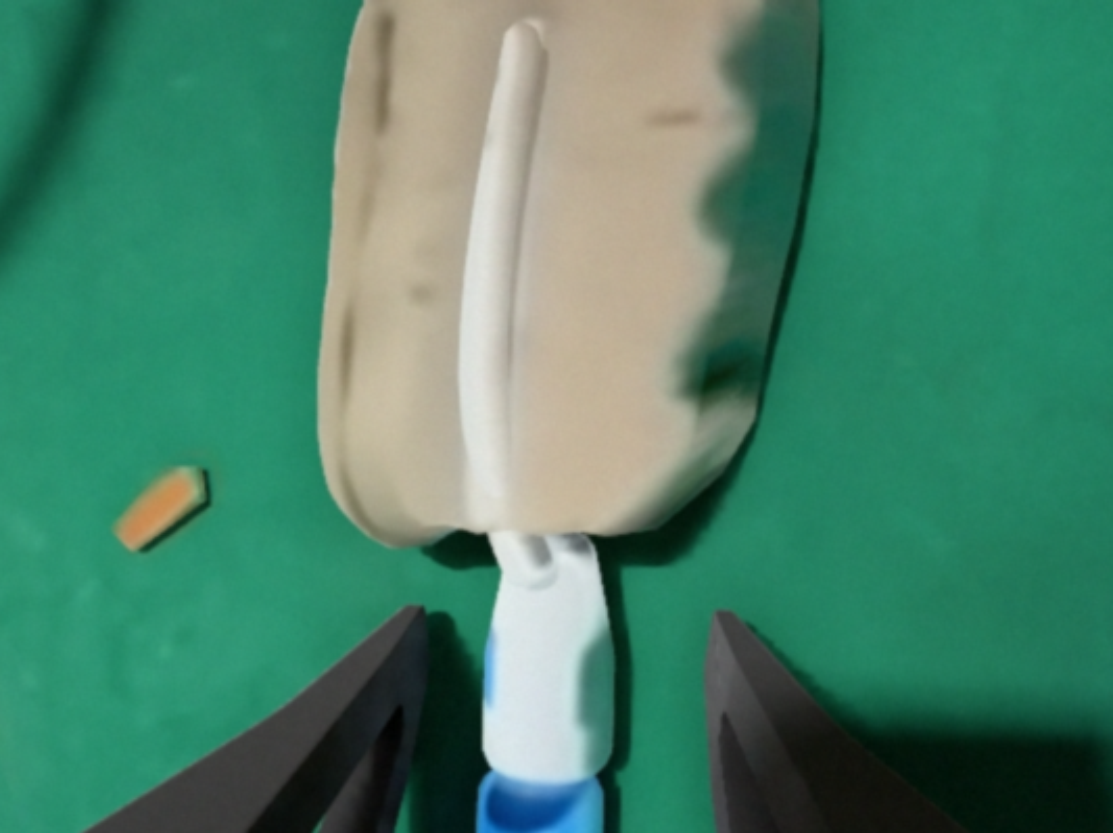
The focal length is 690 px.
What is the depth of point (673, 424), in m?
0.093
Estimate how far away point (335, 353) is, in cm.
9.7
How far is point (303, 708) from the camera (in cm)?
7.7
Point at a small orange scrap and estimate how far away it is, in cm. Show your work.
Location: (176, 489)
Endpoints: (119, 538), (202, 469)
Size in the image = √((202 − 119)² + (538 − 469)²) = 108 px
Real size ≈ 1.7 cm
Distance from the camera = focal length × real size ÷ size in the image = 690 × 1.7 ÷ 108 = 10.9 cm
